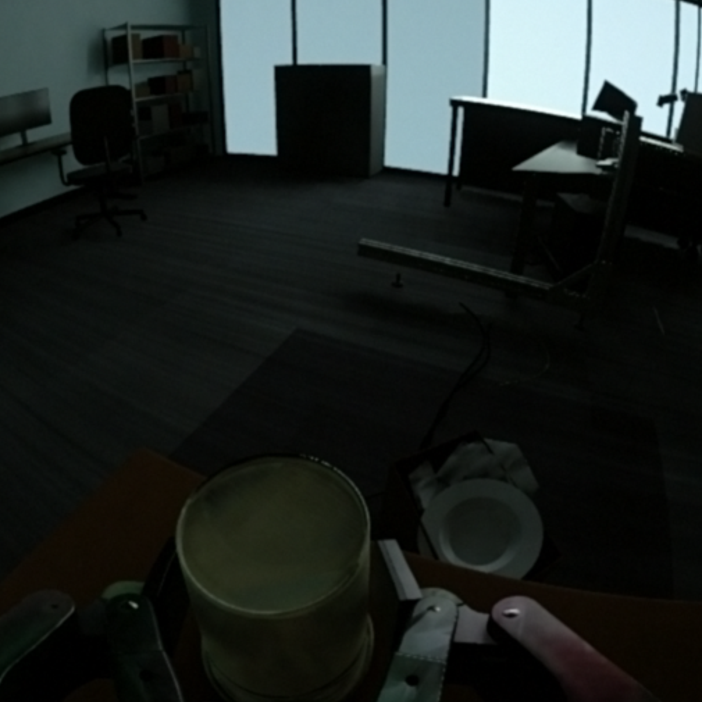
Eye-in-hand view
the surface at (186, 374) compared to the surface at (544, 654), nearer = the surface at (544, 654)
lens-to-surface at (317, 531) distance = 0.4 feet
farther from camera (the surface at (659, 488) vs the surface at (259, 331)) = the surface at (259, 331)
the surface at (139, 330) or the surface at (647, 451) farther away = the surface at (139, 330)
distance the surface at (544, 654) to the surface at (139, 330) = 6.8 feet
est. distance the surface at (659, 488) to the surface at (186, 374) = 5.9 feet
